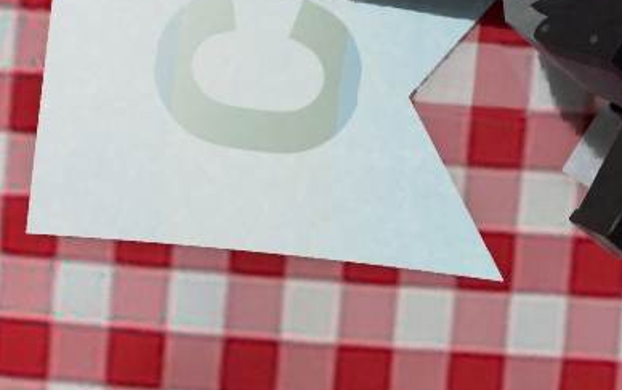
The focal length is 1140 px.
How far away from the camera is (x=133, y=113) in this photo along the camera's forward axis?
369mm

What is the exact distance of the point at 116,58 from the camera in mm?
369

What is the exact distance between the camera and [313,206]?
371 mm

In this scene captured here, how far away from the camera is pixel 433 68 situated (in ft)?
1.223

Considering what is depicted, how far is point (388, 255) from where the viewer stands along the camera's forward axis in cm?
37.3

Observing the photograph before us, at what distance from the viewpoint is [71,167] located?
369 mm

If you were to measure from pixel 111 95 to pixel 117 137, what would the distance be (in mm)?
14

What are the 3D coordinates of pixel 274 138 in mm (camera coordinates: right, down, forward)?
(-12, -18, 371)

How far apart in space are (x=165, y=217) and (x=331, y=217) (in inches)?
2.11

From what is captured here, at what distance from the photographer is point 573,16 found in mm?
278

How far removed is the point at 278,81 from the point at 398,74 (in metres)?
0.039

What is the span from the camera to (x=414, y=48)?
372 mm

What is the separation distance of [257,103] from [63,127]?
0.063 metres

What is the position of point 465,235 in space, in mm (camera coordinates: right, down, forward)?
(50, 13, 374)

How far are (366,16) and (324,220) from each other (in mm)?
67

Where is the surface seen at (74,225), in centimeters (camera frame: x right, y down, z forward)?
(-7.7, 1.0, 36.9)

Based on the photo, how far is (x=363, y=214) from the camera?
0.372m

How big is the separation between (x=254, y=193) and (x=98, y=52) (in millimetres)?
68
